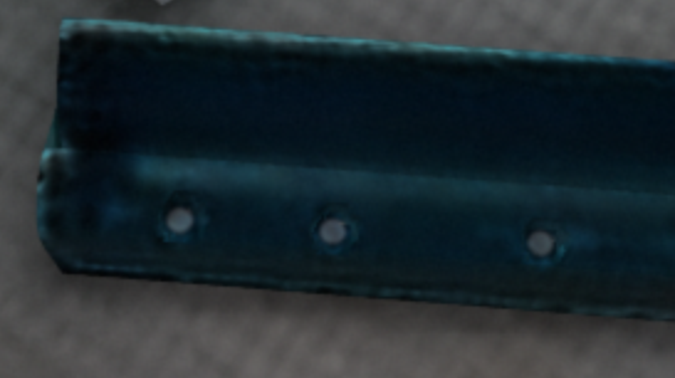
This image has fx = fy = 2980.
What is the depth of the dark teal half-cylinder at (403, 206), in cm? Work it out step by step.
True span ≈ 6.6 cm
Endpoints: (396, 298), (416, 42)
Span in pixels = √((416 − 396)² + (298 − 42)²) = 257 px
Depth = focal length × true span / span in pixels = 2980 × 6.6 / 257 = 76.5 cm
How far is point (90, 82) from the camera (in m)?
0.733
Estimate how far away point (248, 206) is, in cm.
71.4
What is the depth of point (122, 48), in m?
0.742
